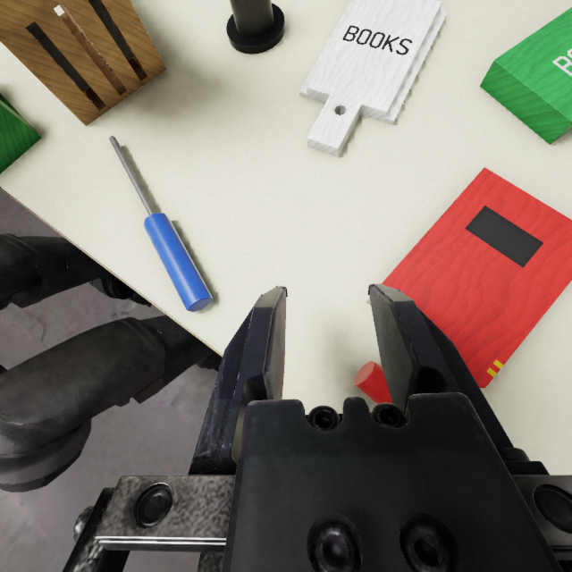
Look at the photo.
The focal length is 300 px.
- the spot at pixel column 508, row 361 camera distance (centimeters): 15.6
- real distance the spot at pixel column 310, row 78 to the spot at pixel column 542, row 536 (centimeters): 24.5
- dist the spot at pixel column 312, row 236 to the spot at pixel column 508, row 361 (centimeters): 12.4
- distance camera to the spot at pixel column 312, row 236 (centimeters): 18.6
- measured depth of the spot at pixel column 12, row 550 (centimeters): 88.9
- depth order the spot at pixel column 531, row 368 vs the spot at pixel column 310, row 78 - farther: spot at pixel column 310, row 78
